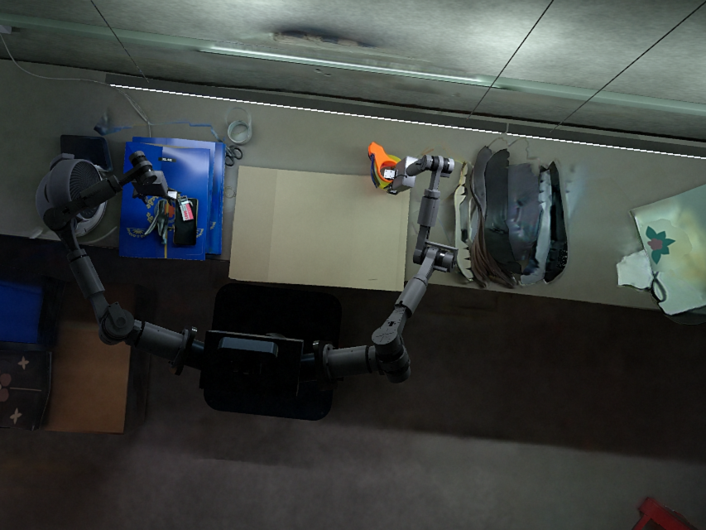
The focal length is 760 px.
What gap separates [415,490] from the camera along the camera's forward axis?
3360 millimetres

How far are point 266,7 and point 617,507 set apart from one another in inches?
102.93

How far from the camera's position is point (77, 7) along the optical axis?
7.825 feet

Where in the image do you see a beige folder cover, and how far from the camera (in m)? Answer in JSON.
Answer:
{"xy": [329, 208], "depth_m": 2.681}

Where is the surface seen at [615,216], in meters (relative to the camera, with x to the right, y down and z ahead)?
(0.949, -0.175, 2.737)

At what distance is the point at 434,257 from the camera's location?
2.324 m

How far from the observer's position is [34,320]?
111.94 inches

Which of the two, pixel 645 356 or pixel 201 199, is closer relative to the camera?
pixel 201 199

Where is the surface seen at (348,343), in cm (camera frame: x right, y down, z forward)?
(-2.2, 35.1, 339.8)

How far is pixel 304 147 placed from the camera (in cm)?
270.5

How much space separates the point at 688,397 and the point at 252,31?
2.512 m

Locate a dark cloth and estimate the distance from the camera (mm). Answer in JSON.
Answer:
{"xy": [525, 234], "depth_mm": 2700}

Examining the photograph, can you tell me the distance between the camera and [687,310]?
2.706 m

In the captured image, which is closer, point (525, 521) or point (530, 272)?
point (530, 272)

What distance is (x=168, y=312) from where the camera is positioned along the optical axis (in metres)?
3.373

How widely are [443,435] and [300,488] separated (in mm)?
676

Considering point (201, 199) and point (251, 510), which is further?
point (251, 510)

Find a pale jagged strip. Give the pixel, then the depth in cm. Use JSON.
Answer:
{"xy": [458, 242], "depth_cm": 265.5}

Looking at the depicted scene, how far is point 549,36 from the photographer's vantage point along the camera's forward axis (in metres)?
2.199

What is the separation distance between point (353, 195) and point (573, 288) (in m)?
0.855
